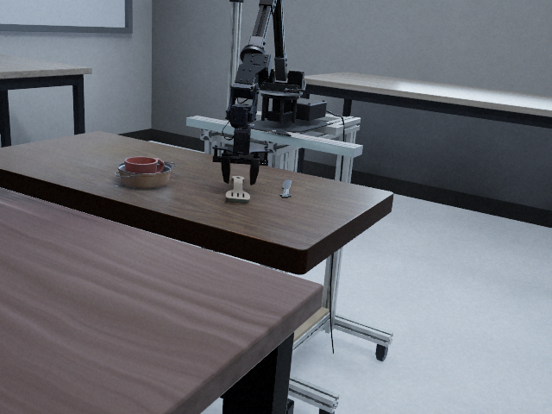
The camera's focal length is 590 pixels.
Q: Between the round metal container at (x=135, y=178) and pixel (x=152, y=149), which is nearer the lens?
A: round metal container at (x=135, y=178)
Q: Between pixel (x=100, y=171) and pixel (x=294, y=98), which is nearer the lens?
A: pixel (x=100, y=171)
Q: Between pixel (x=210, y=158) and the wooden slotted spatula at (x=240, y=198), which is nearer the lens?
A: wooden slotted spatula at (x=240, y=198)
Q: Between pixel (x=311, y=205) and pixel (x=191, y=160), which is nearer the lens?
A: pixel (x=311, y=205)
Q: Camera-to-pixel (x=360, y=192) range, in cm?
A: 114.2
